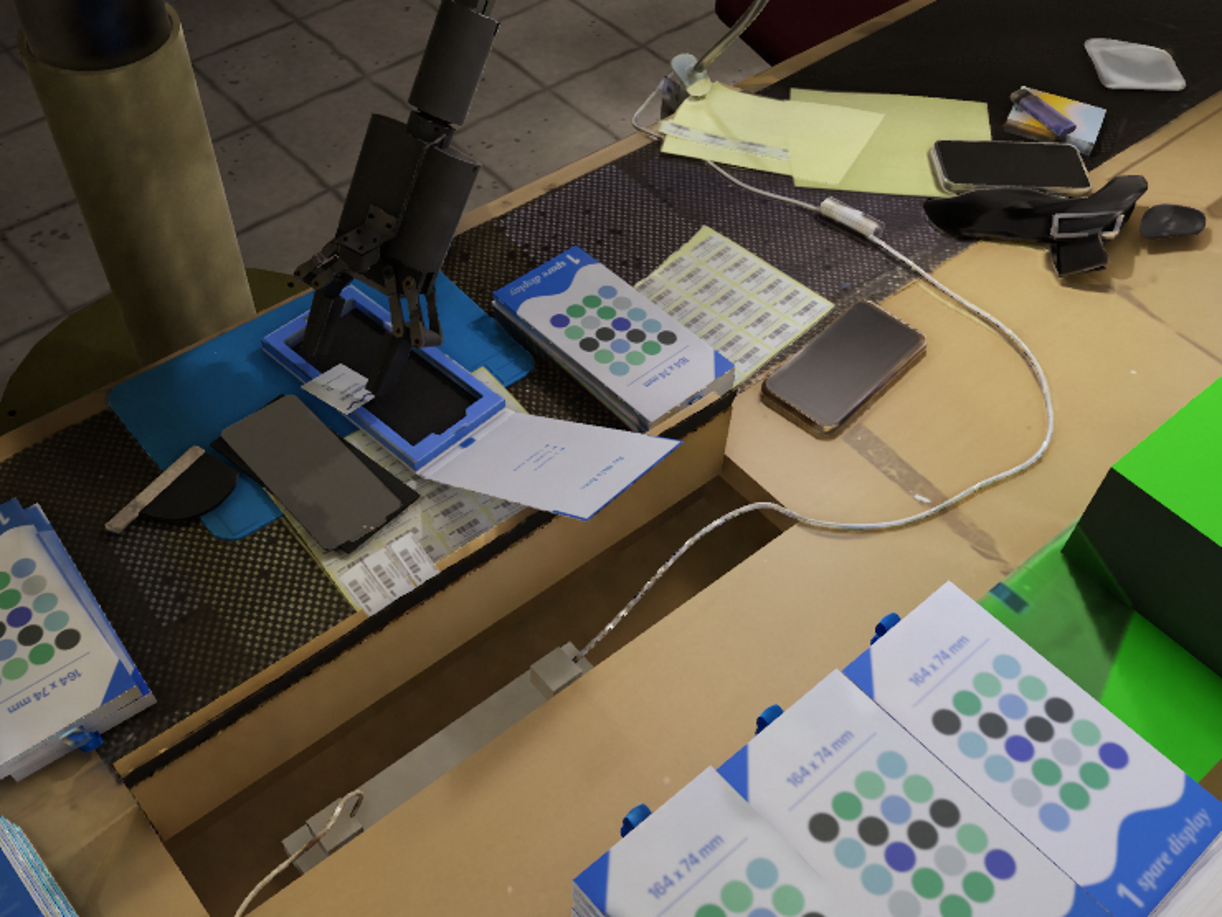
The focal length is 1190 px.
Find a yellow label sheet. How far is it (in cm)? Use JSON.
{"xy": [776, 147], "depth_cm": 128.1}
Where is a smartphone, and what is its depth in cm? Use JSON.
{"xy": [800, 389], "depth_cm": 106.4}
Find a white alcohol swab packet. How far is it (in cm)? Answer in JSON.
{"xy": [337, 394], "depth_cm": 102.0}
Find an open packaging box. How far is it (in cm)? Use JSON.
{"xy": [568, 470], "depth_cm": 90.2}
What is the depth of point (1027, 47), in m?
1.433
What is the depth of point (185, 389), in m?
1.043
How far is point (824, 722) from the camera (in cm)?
70.2
